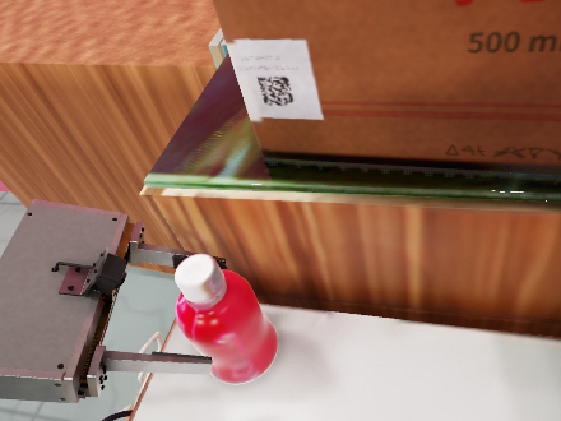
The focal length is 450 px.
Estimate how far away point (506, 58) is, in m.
0.292
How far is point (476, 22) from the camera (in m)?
0.280
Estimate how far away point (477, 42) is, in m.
0.289
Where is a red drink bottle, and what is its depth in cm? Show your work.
Pixel: (242, 336)
Edge pixels: (196, 348), (261, 310)
Span in pixels = sqrt((261 - 196)^2 + (348 - 310)^2) = 75 px
True span ≈ 6.4 cm
Depth = focal length * true span / span in pixels = 450 * 6.4 / 75 = 38.4 cm
